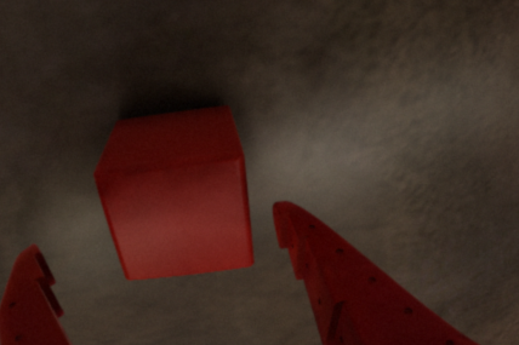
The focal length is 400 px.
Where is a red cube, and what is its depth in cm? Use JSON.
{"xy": [188, 182], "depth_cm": 9.5}
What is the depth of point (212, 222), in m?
0.100
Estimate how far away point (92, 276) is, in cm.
15.4
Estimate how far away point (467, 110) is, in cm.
13.6
